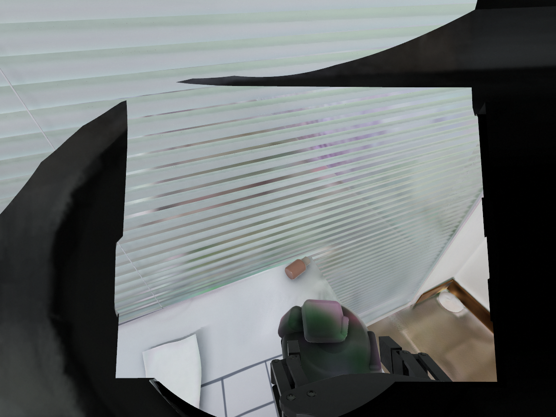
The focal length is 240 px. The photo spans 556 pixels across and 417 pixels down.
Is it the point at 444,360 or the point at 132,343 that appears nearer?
the point at 132,343

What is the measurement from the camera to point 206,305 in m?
0.463

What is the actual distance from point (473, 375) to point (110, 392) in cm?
145.3

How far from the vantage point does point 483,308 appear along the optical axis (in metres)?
1.137

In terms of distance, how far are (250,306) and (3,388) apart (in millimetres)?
484

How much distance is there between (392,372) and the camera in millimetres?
165

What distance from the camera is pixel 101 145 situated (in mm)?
15

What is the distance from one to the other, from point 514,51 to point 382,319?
1.385 metres

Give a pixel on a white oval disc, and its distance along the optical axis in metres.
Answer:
(443,297), 1.248 metres

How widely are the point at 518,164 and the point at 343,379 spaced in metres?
0.148

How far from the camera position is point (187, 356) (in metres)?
0.378

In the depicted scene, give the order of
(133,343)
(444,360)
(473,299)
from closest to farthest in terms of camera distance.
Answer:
(133,343) → (444,360) → (473,299)

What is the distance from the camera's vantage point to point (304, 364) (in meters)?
0.215

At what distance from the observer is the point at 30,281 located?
0.045ft

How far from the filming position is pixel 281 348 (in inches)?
15.90

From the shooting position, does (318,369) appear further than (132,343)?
No

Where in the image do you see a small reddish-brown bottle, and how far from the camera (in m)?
[294,266], 0.492 m

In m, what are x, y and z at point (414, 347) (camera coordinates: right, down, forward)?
(0.609, 0.621, 1.089)

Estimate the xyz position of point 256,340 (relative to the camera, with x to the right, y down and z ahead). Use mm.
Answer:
(-37, 224, 414)
